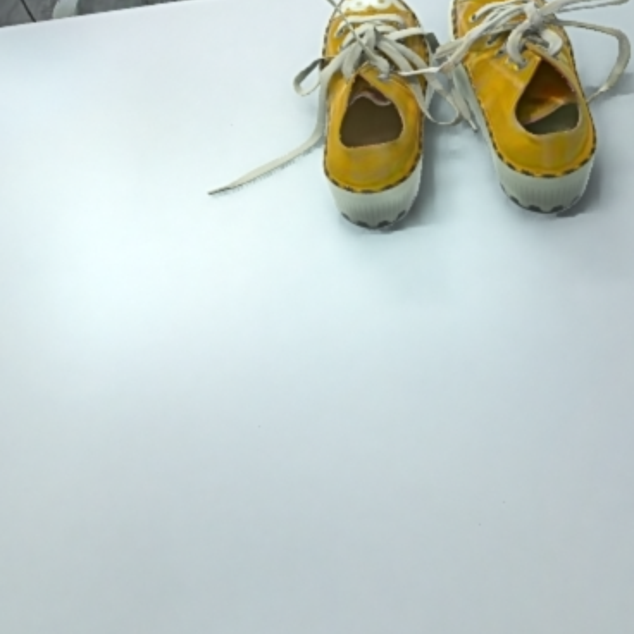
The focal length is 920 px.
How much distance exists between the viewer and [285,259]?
0.604m

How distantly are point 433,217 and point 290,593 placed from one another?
0.881ft

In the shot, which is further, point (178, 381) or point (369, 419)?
point (178, 381)

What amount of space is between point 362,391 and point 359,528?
0.084 meters

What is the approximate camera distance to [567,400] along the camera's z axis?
50.6 cm

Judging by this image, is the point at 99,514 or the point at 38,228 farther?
the point at 38,228

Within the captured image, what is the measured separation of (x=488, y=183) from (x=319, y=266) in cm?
13.1

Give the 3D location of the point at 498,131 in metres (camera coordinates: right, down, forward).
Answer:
(0.117, -0.120, 0.601)

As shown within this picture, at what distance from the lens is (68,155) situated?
71.2cm

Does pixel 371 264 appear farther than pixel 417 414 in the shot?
Yes

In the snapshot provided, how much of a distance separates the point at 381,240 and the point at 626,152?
0.177m

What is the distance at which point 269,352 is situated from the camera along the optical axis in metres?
0.554

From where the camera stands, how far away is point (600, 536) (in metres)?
0.454

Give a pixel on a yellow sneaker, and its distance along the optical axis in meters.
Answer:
(391, 112), 0.659 meters

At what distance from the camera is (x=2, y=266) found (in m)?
0.636

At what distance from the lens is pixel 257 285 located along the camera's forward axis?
23.29 inches

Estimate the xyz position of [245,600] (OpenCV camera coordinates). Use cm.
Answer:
(-3.5, 13.6, 45.4)

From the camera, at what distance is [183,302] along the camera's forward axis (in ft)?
1.936
